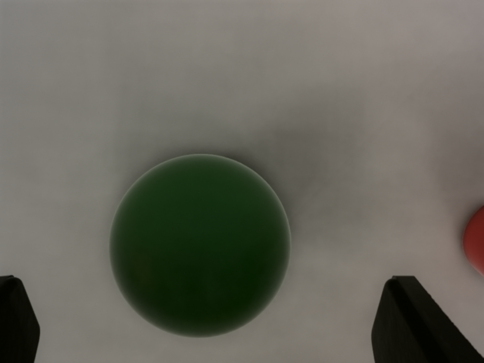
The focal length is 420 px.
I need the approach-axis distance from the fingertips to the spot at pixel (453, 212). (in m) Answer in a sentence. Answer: Along where the gripper points, the separation between its tips and the spot at pixel (453, 212) is 0.039 m.
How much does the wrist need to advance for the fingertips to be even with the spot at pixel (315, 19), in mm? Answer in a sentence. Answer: Along where the gripper points, the separation between its tips and the spot at pixel (315, 19) is 57 mm.
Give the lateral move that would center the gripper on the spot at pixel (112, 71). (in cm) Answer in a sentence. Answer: With respect to the gripper tips, the lateral displacement of the spot at pixel (112, 71) is 2.8 cm left.
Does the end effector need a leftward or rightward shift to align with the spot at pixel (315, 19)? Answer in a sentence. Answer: From the hand's current position, the spot at pixel (315, 19) is to the right.
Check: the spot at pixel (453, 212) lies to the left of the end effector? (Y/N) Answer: N
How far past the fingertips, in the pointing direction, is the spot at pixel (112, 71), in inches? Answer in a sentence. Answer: To be level with the spot at pixel (112, 71), the gripper must still advance 2.1 in.
